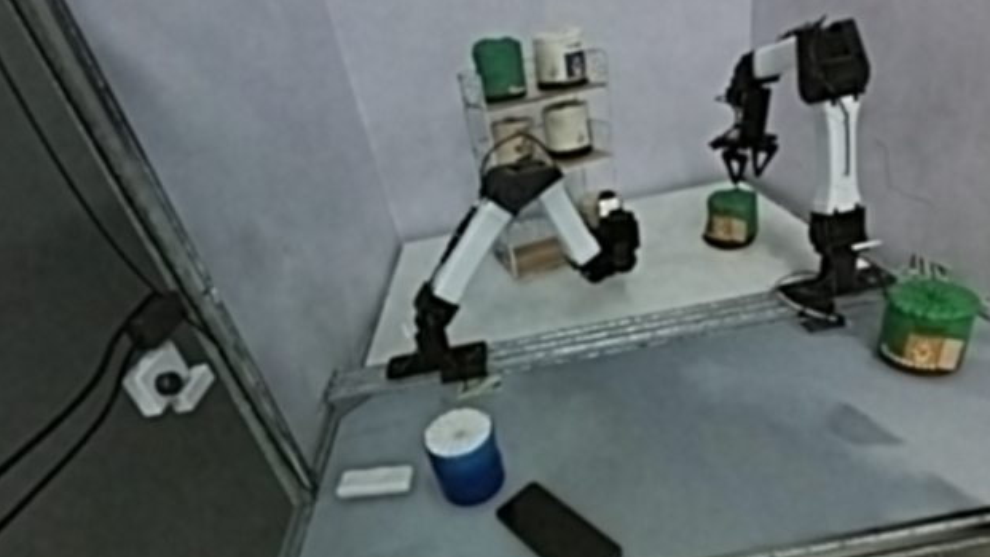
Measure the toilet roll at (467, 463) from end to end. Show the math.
Physical span ≈ 13.7 cm
Edge pixels: (451, 412), (481, 504)
Span in the image = √((481 − 451)² + (504 − 412)²) = 97 px
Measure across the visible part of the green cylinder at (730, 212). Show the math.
Physical span ≈ 14.8 cm
Edge pixels: (730, 188), (730, 250)
Span in the image = 250 − 188 = 62 px
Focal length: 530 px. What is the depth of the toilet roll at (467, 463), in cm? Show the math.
Distance from the camera = focal length × physical span / span in the image = 530 × 13.7 / 97 = 74.9 cm
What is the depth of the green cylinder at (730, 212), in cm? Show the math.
Distance from the camera = focal length × physical span / span in the image = 530 × 14.8 / 62 = 126.5 cm
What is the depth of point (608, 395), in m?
0.918
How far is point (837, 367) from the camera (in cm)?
87.6
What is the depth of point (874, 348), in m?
0.901
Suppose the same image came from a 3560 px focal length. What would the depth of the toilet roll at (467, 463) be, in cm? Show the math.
Distance from the camera = focal length × physical span / span in the image = 3560 × 13.7 / 97 = 502.8 cm
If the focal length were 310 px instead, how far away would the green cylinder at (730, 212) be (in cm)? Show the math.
Distance from the camera = focal length × physical span / span in the image = 310 × 14.8 / 62 = 74.0 cm
